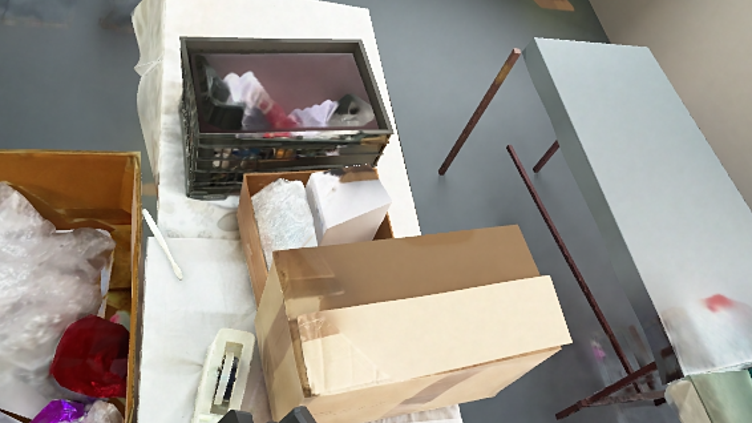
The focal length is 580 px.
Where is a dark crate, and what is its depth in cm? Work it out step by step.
Pixel: (275, 150)
Edge pixels: (183, 117), (385, 108)
Span in the image = √((385 - 183)² + (117 - 108)²) = 202 px
True span ≈ 44.5 cm
Distance = focal length · true span / span in the image = 580 · 44.5 / 202 = 127.8 cm
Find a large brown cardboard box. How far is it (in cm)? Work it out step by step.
Pixel: (477, 307)
Edge pixels: (259, 348), (555, 290)
Span in the image = √((555 - 259)² + (348 - 290)²) = 302 px
True span ≈ 54.0 cm
Distance = focal length · true span / span in the image = 580 · 54.0 / 302 = 103.7 cm
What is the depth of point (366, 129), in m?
1.295
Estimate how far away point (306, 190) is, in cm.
119.5
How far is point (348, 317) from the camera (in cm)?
88.0
